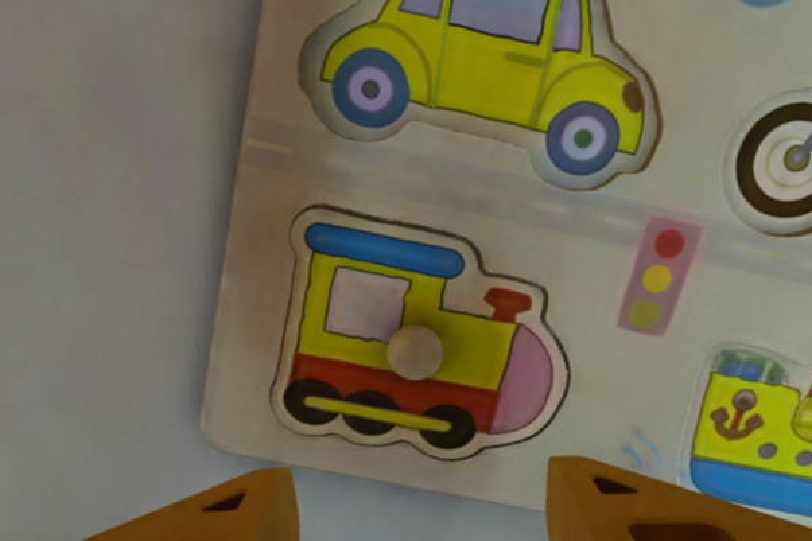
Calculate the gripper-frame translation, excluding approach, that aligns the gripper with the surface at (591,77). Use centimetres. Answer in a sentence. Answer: The end effector points straight at the surface at (591,77) after shifting 3.8 cm to the right and 4.9 cm up.
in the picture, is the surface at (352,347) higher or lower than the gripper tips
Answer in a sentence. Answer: The surface at (352,347) is higher in the picture.
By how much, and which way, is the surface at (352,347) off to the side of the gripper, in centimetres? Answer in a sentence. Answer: To line the gripper up with the surface at (352,347), it needs to move 1.5 cm to the left.
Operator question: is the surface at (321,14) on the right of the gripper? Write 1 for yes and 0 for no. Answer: 0
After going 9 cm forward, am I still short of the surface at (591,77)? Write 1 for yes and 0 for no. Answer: 0
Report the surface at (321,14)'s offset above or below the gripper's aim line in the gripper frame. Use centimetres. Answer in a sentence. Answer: Viewed through the wrist-mounted camera, the surface at (321,14) is displaced vertically from the gripper's boresight by 6.2 cm up.
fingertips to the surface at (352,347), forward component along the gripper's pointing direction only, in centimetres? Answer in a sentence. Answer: The along-axis distance from the fingertips to the surface at (352,347) works out to 5.0 cm.
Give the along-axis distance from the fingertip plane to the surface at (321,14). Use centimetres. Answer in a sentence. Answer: The forward distance from the fingertips along the tool axis to the surface at (321,14) is 6.4 cm.
